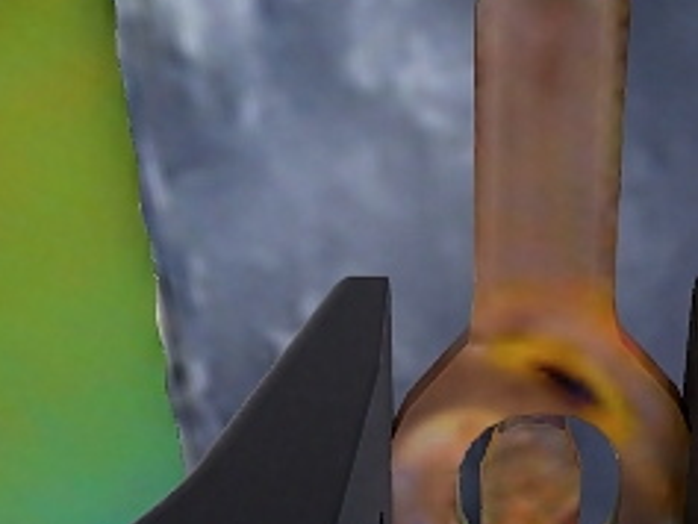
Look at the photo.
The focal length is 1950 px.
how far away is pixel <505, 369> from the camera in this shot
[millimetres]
118
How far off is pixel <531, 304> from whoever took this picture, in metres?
0.116
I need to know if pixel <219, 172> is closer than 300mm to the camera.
Yes.
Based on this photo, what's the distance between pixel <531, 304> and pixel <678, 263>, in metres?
0.042
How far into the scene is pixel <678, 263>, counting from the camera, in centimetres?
15.4
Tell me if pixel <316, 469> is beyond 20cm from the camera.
No.
